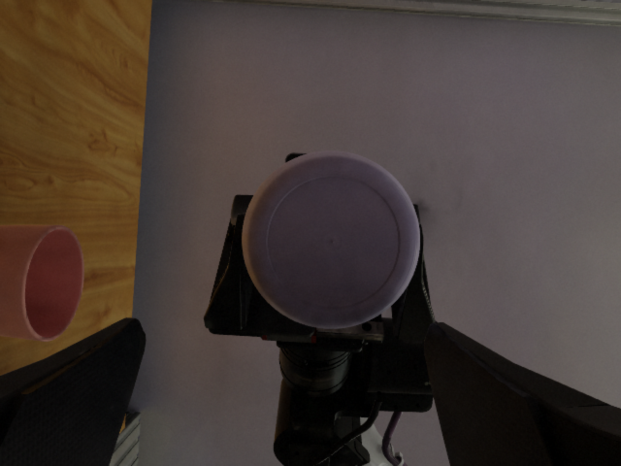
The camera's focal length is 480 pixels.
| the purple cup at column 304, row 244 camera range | 15 cm |
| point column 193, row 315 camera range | 84 cm |
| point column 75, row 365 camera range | 10 cm |
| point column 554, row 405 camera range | 8 cm |
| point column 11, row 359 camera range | 46 cm |
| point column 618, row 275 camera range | 83 cm |
